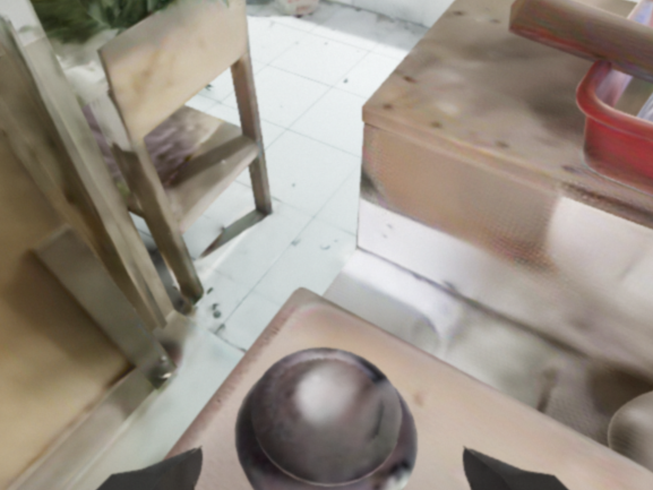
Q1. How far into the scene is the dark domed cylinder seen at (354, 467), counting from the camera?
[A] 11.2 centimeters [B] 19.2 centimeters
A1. [A] 11.2 centimeters

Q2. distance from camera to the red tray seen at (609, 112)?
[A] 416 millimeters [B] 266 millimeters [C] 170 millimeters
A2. [B] 266 millimeters

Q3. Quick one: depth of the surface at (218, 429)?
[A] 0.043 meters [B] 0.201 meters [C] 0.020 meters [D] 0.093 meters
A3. [B] 0.201 meters

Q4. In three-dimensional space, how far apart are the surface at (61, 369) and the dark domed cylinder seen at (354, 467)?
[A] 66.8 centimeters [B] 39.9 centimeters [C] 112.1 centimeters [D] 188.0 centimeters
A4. [C] 112.1 centimeters

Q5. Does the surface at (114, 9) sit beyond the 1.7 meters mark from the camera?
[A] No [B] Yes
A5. [A] No

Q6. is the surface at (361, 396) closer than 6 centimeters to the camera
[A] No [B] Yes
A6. [A] No

